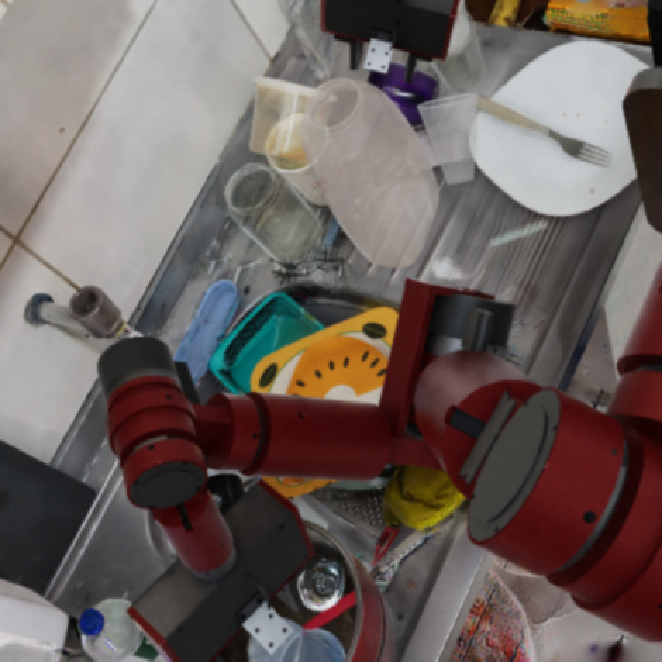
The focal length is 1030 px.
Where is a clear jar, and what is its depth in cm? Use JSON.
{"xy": [245, 193], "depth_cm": 130.1}
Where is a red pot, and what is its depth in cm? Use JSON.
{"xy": [361, 633], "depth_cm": 94.3}
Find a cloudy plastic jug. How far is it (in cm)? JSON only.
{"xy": [372, 165], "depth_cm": 109.6}
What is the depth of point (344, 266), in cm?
130.1
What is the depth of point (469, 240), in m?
1.249
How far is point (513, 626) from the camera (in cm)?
176.0
